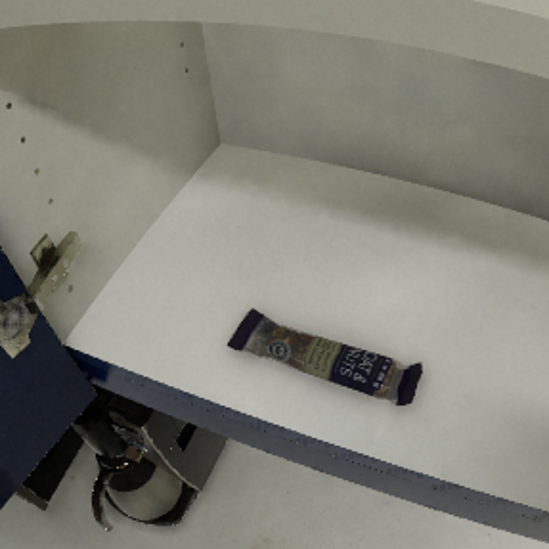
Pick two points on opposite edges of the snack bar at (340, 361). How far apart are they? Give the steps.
True span ≈ 15.9 cm
Edges: (237, 328), (416, 386)
Span in pixels = √((416 − 237)² + (386 − 328)²) = 188 px
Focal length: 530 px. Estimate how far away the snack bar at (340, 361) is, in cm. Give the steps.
Distance = focal length × true span ÷ span in pixels = 530 × 15.9 ÷ 188 = 44.8 cm
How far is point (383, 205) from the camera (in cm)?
55.6
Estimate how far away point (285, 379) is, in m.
0.44
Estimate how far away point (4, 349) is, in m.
0.38
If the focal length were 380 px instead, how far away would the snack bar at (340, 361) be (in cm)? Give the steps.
Distance = focal length × true span ÷ span in pixels = 380 × 15.9 ÷ 188 = 32.1 cm
